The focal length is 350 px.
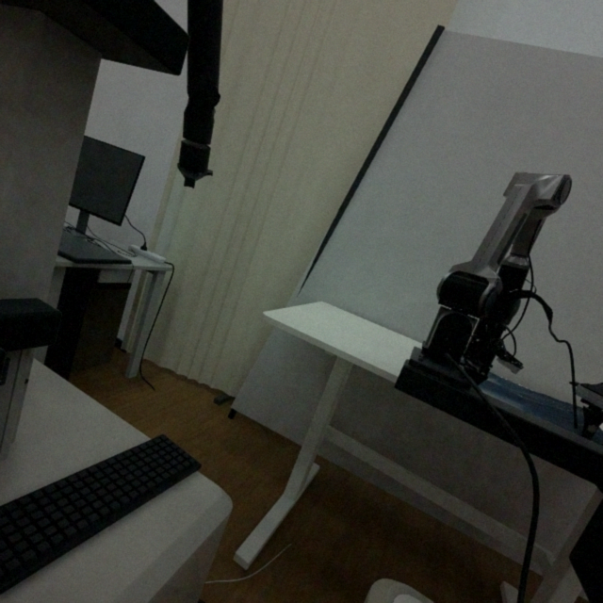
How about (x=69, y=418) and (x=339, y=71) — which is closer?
(x=69, y=418)

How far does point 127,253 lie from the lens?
1.676m

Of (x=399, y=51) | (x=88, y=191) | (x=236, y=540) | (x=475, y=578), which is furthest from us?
(x=88, y=191)

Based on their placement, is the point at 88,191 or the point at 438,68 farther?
the point at 88,191

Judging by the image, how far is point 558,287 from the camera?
4.213 feet

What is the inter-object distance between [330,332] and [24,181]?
2.537 feet

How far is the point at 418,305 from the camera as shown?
56.60 inches

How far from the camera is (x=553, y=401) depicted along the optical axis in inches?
42.73

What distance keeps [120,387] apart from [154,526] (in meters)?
1.223

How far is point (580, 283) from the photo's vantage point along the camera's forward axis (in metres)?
1.262

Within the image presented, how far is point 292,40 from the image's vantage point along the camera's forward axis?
1615mm

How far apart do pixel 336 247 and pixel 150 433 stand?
1.111 m

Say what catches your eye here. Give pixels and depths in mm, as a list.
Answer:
- keyboard (138, 480): 680 mm

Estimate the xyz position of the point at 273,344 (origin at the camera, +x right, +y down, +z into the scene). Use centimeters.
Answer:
(-13.1, 20.2, 164.9)

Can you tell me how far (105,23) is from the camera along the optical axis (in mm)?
430

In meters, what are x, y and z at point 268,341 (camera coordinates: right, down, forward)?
(-0.154, 0.190, 1.656)

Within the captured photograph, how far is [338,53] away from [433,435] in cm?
174.4

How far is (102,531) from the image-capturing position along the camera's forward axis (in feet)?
1.913
